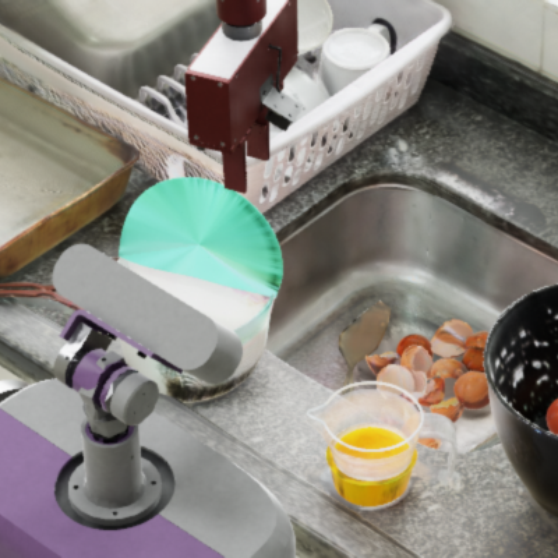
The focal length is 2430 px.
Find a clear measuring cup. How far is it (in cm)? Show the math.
Location: (346, 408)
Endpoints: (318, 433), (454, 427)
Size in the image = √((454 − 318)² + (433 − 427)²) = 136 px
True size ≈ 13.1 cm
Depth = focal length × true size / size in the image = 2430 × 13.1 / 136 = 234.1 cm
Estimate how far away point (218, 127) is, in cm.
222.5
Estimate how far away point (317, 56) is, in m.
2.865
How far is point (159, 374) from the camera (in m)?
2.414
